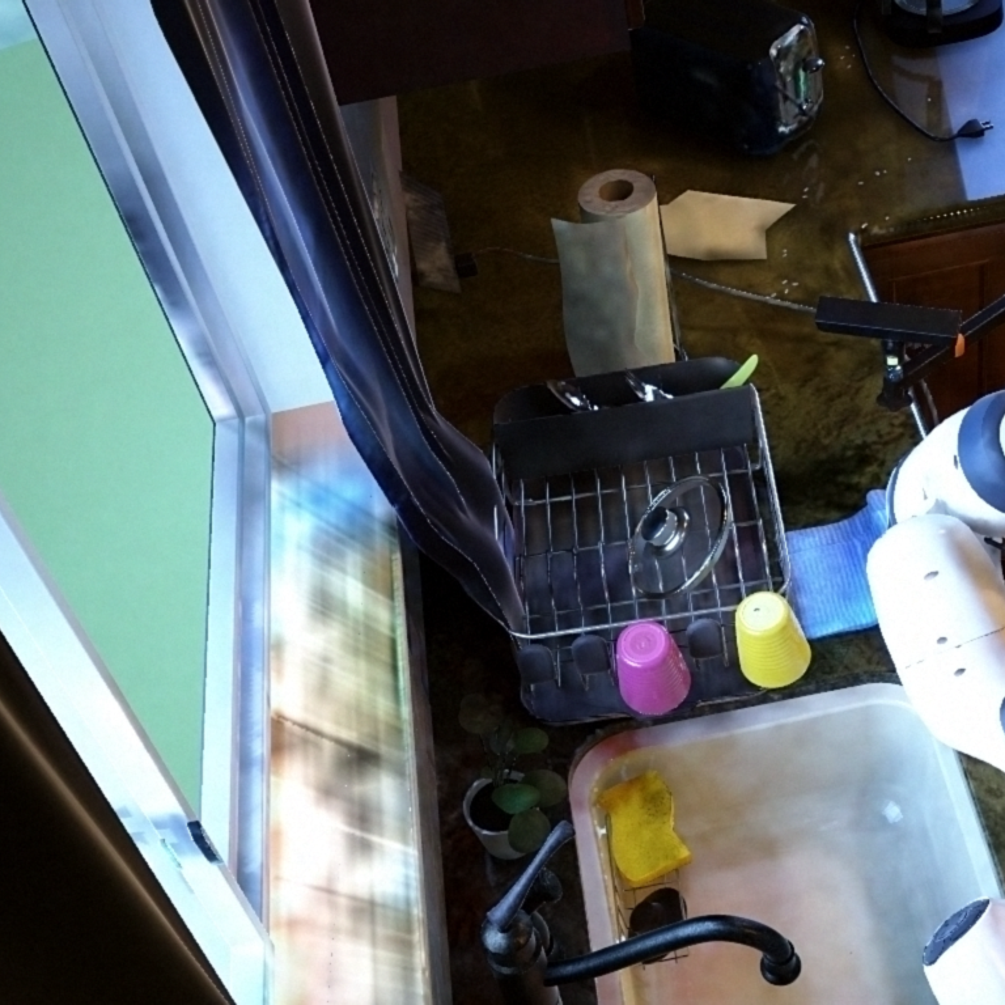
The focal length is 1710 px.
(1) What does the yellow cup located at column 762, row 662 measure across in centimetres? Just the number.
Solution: 7
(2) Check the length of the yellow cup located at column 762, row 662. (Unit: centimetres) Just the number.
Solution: 10
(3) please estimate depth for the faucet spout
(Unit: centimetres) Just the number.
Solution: 139
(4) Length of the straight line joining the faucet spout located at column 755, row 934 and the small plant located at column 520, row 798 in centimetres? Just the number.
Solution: 35
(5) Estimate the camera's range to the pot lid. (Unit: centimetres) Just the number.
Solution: 188
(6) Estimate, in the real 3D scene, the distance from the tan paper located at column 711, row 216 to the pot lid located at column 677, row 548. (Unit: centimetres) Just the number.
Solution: 72
